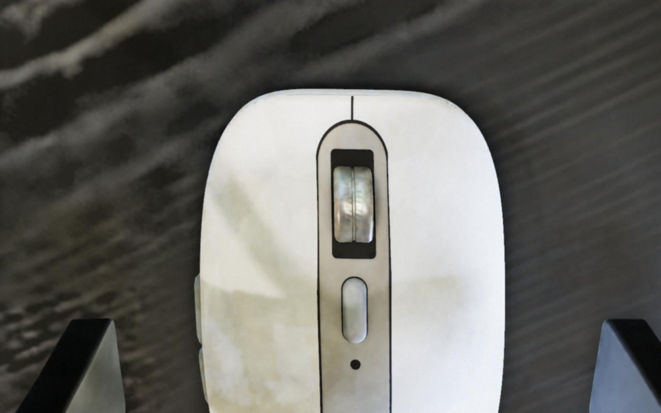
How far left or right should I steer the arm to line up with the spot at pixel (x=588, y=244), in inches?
2.0 in to the right
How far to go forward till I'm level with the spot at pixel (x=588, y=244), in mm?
19 mm
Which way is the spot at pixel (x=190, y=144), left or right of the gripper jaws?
left
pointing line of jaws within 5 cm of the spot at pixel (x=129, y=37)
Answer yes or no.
no
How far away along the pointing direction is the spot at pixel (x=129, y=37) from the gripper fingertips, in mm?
19 mm
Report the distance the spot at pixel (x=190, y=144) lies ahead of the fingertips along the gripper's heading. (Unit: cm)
1.9 cm
